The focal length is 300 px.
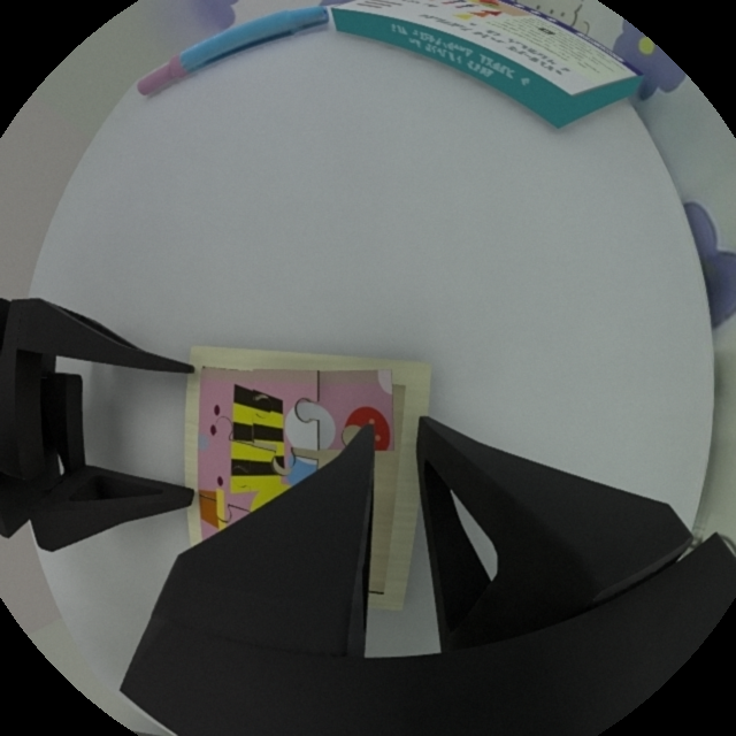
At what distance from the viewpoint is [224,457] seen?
11.5 cm

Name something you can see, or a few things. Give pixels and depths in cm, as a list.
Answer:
- colourful game box (510, 66): 9.5 cm

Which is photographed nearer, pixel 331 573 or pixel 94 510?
pixel 331 573

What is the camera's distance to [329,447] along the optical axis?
109 millimetres

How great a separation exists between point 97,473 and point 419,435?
0.163m

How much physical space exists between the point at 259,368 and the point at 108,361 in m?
0.063

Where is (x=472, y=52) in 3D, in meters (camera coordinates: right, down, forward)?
(0.065, -0.196, 0.102)

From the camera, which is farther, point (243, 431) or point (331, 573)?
point (243, 431)

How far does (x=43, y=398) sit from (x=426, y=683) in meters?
0.185

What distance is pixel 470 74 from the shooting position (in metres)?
0.120

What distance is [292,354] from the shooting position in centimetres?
11.5

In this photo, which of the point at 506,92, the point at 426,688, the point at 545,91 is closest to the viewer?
the point at 426,688

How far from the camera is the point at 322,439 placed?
110 mm

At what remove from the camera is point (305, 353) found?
4.49 inches

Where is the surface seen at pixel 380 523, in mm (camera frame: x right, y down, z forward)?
(5, 61, 106)

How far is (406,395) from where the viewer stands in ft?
0.353

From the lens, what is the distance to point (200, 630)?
0.049 feet

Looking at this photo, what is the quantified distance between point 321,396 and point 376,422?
2.3 cm
